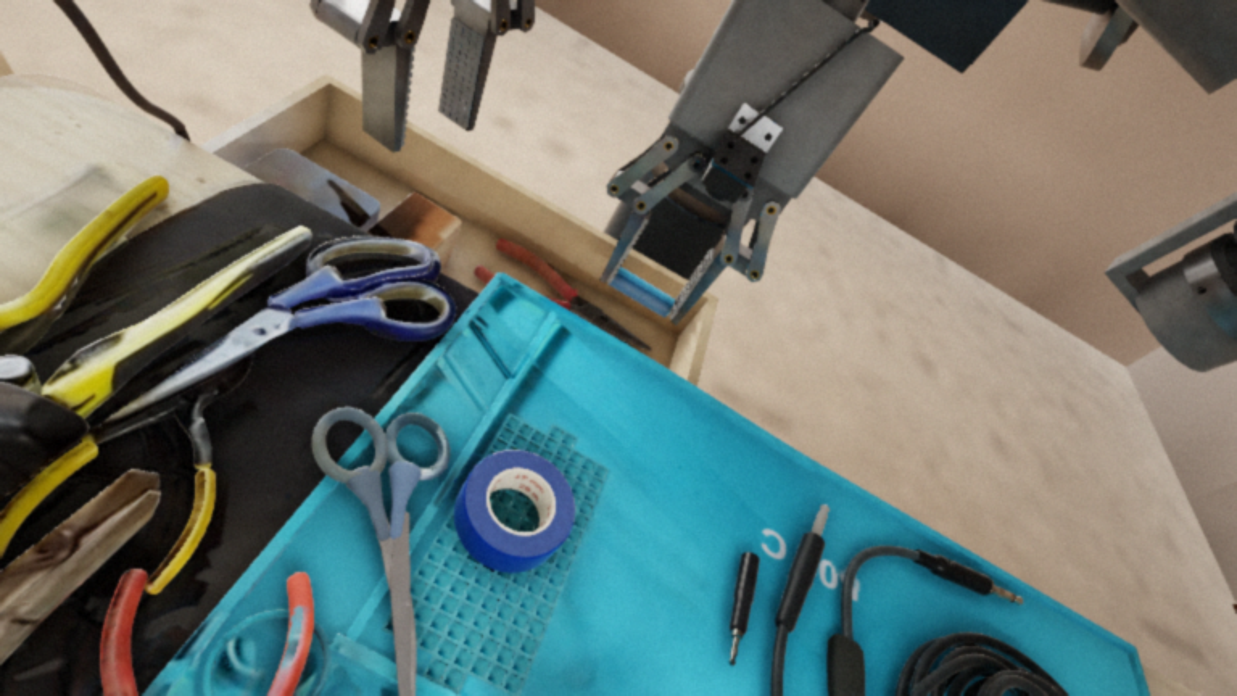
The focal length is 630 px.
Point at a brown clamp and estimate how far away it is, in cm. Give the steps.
Pixel: (105, 519)
Edge pixels: (46, 534), (88, 578)
Span in the image = √((88 − 46)² + (578 − 534)²) = 61 px
True span ≈ 2.0 cm
Distance = focal length × true span ÷ span in the image = 630 × 2.0 ÷ 61 = 20.7 cm
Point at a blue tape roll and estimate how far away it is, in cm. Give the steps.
Pixel: (513, 466)
Edge pixels: (470, 554), (557, 467)
Span in the image = √((557 − 470)² + (554 − 467)²) = 123 px
True span ≈ 5.7 cm
Distance = focal length × true span ÷ span in the image = 630 × 5.7 ÷ 123 = 29.2 cm
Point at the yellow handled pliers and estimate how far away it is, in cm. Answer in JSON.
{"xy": [198, 398], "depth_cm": 27.2}
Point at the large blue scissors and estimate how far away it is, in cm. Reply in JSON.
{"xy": [213, 360], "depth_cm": 28.2}
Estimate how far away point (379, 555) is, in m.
0.274
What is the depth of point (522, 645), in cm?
27.8
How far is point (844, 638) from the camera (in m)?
0.349
